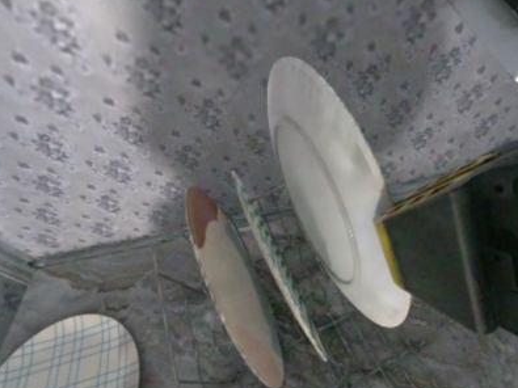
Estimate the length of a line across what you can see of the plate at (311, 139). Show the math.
Physical span ≈ 21.6 cm
Opposite edges: (280, 58), (395, 326)
Span in pixels = sqrt((395 - 280)^2 + (326 - 58)^2) = 292 px
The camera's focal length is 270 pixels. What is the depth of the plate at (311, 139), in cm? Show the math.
Depth = focal length * physical span / span in pixels = 270 * 21.6 / 292 = 20.0 cm
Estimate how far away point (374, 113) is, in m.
0.434
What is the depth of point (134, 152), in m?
0.419
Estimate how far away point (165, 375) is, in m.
0.408
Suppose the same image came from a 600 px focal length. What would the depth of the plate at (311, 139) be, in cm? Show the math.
Depth = focal length * physical span / span in pixels = 600 * 21.6 / 292 = 44.4 cm
